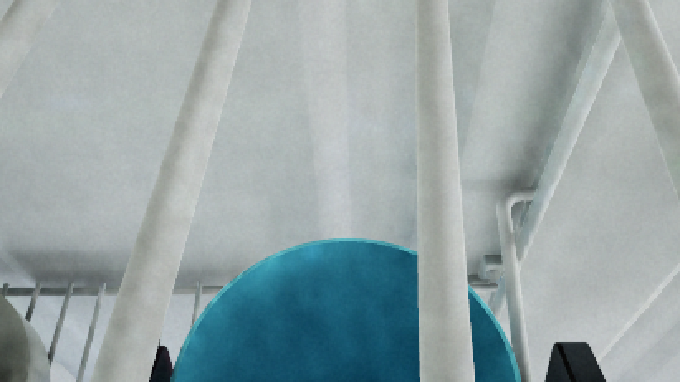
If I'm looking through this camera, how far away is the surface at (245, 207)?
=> About 21.5 cm.
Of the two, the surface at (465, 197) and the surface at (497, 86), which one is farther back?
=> The surface at (465, 197).
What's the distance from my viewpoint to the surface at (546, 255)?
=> About 23.5 cm.
